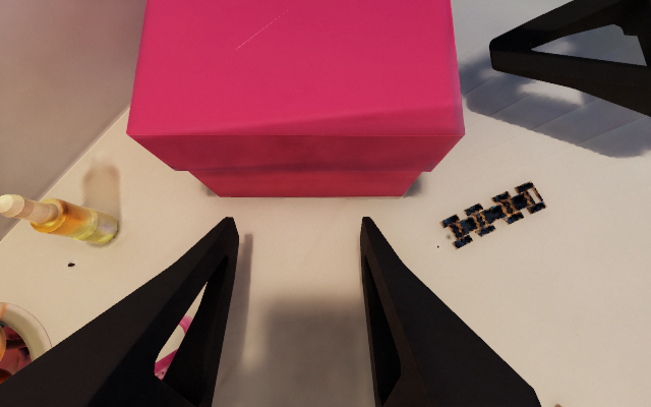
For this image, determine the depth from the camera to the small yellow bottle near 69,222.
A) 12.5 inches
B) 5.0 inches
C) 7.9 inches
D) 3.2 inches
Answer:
B
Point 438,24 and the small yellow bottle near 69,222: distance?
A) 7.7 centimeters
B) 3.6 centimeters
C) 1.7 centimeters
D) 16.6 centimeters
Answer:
D
